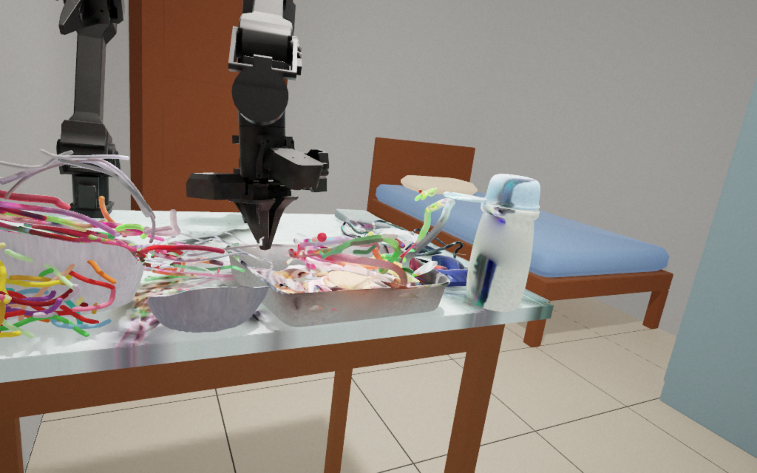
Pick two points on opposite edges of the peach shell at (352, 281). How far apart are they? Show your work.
True size ≈ 6.1 cm
Edges: (326, 276), (373, 285)
Apparent size = sqrt((373 - 326)^2 + (285 - 276)^2) = 48 px
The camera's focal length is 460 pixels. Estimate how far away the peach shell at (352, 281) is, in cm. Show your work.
Depth = focal length * true size / apparent size = 460 * 6.1 / 48 = 58.5 cm
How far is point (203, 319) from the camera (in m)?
0.457
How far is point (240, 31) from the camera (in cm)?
52.9
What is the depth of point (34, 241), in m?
0.410
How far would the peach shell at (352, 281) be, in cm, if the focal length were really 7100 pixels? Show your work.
Depth = focal length * true size / apparent size = 7100 * 6.1 / 48 = 902.3 cm
